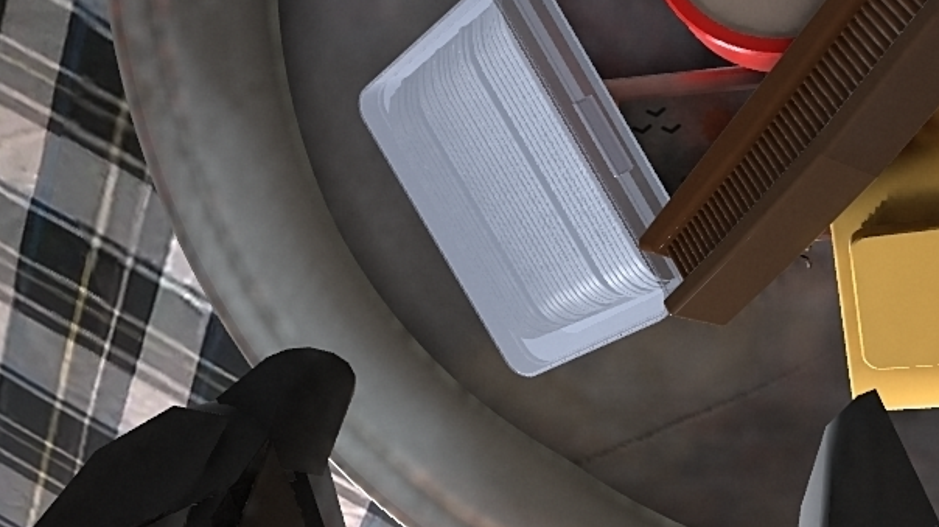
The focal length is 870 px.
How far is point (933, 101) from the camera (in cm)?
13.7
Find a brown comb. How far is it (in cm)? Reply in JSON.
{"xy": [832, 145], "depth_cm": 13.7}
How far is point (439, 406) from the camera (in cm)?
22.7
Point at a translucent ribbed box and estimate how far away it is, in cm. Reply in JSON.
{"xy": [558, 249], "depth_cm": 18.9}
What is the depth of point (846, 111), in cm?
13.6
